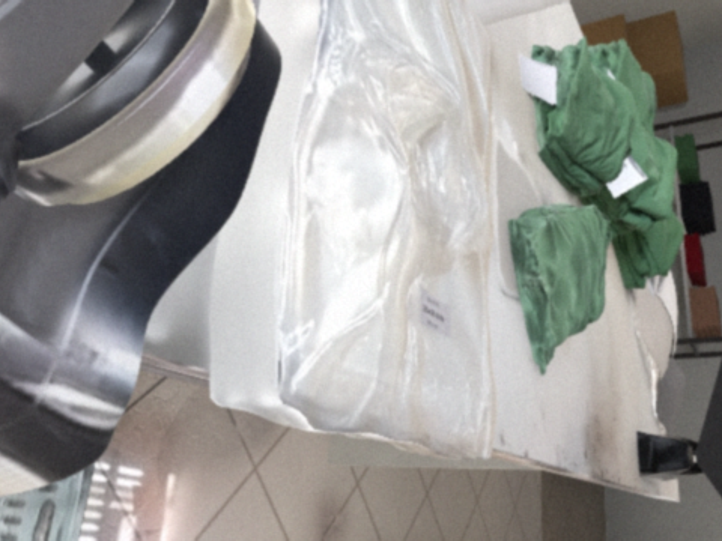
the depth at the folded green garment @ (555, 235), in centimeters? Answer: Around 71.5 cm.
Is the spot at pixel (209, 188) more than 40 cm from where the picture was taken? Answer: No.
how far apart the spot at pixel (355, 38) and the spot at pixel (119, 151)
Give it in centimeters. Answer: Around 23.3 cm.
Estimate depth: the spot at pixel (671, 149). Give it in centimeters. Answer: Around 107.8 cm.
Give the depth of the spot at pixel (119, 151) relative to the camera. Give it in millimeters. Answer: Around 166 mm.
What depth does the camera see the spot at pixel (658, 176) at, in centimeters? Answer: Around 103.0 cm.
